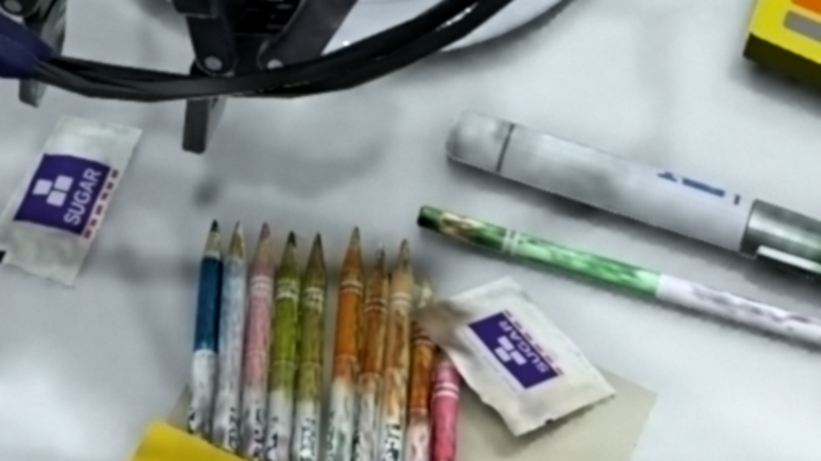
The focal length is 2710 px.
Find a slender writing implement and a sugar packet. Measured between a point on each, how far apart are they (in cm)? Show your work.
Slender writing implement: pixel (303, 390), depth: about 76.7 cm
Sugar packet: pixel (531, 370), depth: about 77.8 cm
Gap across the image: about 6.6 cm
Depth gap = 77.8 - 76.7 = 1.1 cm
Distance = sqrt(gap across the image^2 + depth gap^2) = sqrt(6.6^2 + 1.1^2) = 6.7 cm
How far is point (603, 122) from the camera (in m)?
0.855
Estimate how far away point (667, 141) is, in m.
0.851
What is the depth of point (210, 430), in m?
0.757
